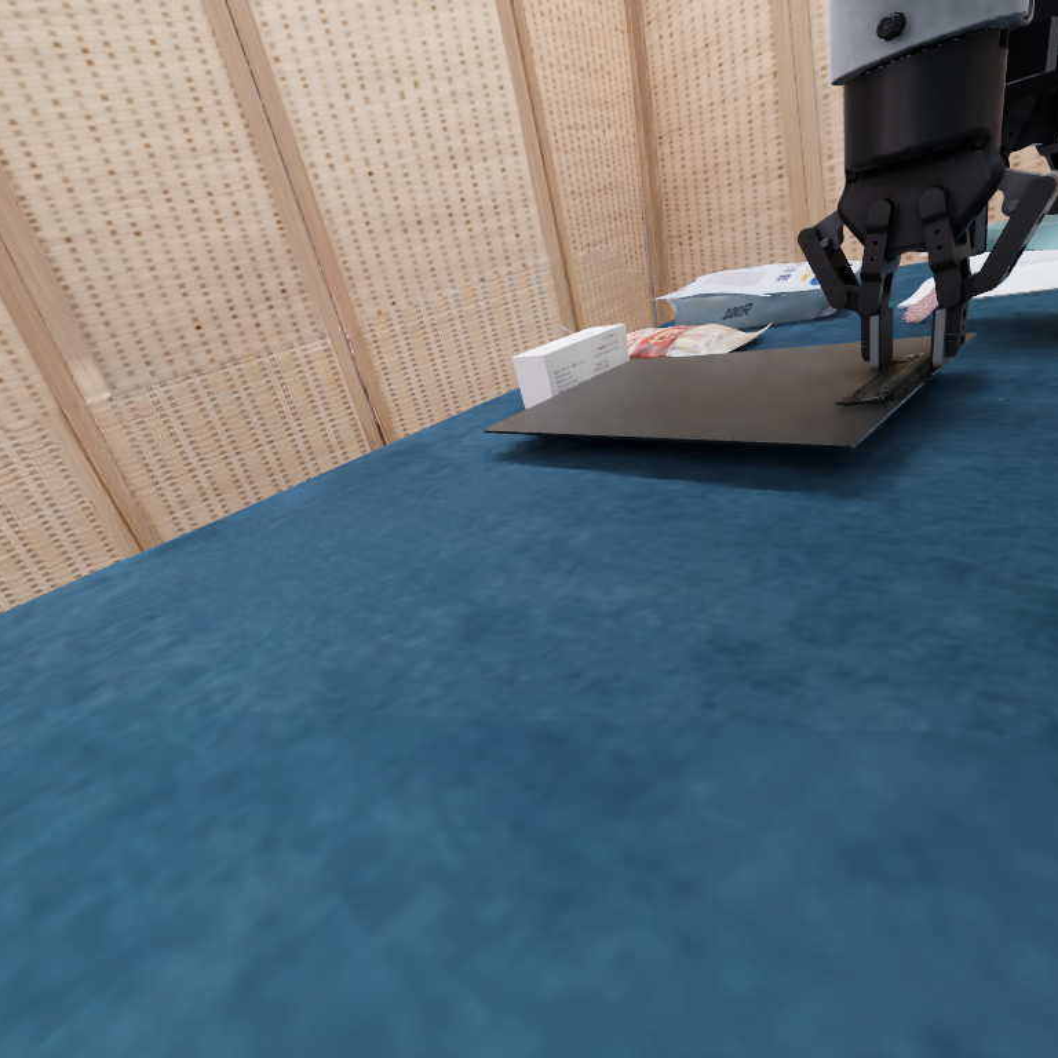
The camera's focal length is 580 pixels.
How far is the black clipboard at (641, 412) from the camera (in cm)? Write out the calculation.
Real span ≈ 32.3 cm
Edges: (493, 424), (917, 390)
Span in pixels = √((917 - 493)² + (424 - 390)²) = 425 px
Depth = focal length · real span / span in pixels = 580 · 32.3 / 425 = 44.1 cm
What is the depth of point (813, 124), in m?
1.198
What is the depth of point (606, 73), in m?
1.371
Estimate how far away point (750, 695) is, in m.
0.204
